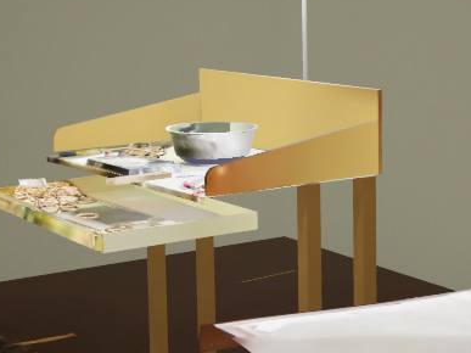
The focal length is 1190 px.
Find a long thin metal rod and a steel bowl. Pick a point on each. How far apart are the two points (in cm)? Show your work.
Long thin metal rod: pixel (94, 151), depth ≈ 318.8 cm
Steel bowl: pixel (233, 146), depth ≈ 297.9 cm
Gap across the image ≈ 38.0 cm
Depth gap = 318.8 - 297.9 = 20.9 cm
Total distance = √(gap across the image² + depth gap²) = √(38.0² + 20.9²) = 43.4 cm
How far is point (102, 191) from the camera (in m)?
3.18
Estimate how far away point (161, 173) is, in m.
2.81
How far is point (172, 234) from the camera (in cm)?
256.8
